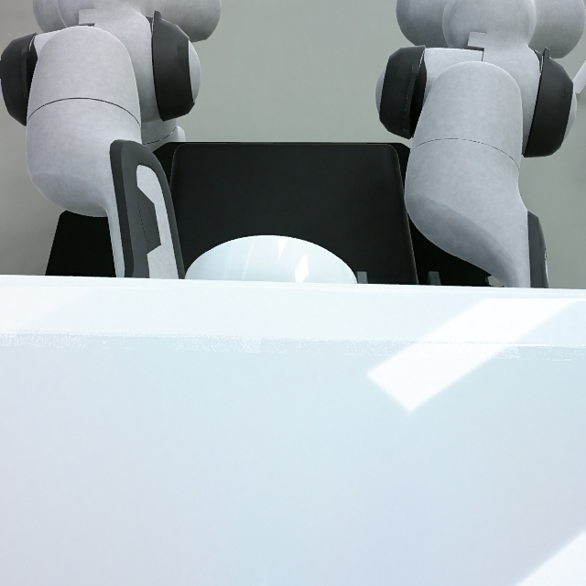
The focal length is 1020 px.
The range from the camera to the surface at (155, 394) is 0.21 m.
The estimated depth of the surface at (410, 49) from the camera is 1.12 m.
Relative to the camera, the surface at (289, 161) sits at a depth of 1.32 m.
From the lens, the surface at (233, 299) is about 0.23 m away.
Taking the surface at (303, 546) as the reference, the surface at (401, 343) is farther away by 0.04 m.
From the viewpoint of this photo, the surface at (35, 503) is 0.19 m away.
